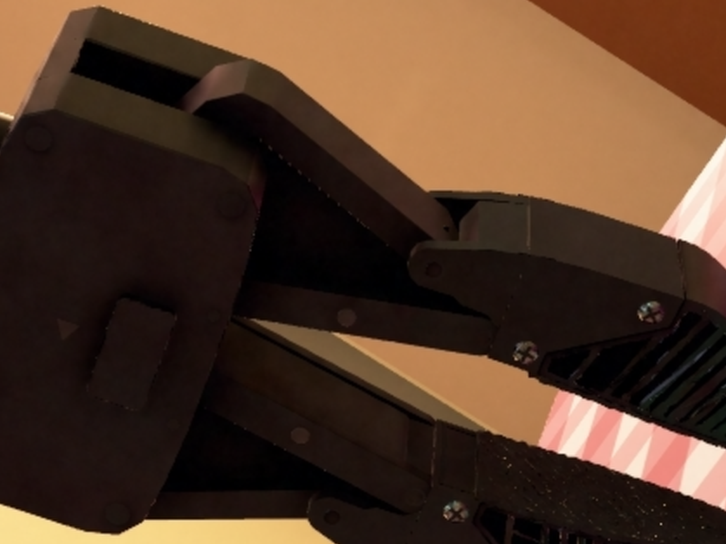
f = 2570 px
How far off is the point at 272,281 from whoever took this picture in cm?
47.2 centimetres
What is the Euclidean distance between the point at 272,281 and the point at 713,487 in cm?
44.7 centimetres
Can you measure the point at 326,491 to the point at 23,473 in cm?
5.8 centimetres
